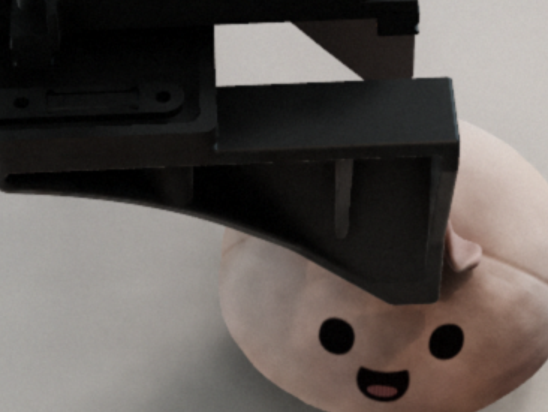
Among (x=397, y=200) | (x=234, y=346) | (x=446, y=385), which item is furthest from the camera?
(x=234, y=346)

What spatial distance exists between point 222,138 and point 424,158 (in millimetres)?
52

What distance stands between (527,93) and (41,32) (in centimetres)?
21.5

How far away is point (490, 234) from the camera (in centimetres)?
58.6

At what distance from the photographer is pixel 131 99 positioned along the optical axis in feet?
1.663

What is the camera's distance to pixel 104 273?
0.668 meters

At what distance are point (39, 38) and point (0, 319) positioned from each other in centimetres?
17.5

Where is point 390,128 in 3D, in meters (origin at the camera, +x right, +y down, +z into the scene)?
(0.025, -0.017, 0.509)

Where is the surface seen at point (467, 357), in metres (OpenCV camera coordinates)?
(0.048, 0.037, 0.593)

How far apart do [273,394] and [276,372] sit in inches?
1.90

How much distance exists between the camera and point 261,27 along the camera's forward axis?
693mm

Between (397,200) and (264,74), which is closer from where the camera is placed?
(397,200)

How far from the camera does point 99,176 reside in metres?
0.518

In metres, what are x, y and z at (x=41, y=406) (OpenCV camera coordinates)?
(-0.064, 0.055, 0.656)

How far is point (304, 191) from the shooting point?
54.1cm

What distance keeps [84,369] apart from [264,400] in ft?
0.165

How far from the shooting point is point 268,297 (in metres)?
0.596

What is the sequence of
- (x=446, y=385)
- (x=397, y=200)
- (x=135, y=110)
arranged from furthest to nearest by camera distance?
(x=446, y=385) > (x=397, y=200) > (x=135, y=110)

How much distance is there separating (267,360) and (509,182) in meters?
0.076

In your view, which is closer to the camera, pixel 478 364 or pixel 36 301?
pixel 478 364

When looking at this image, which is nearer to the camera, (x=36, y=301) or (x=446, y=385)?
(x=446, y=385)

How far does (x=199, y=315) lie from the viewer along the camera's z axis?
2.175 ft

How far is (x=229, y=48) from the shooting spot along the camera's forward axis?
69.1 centimetres
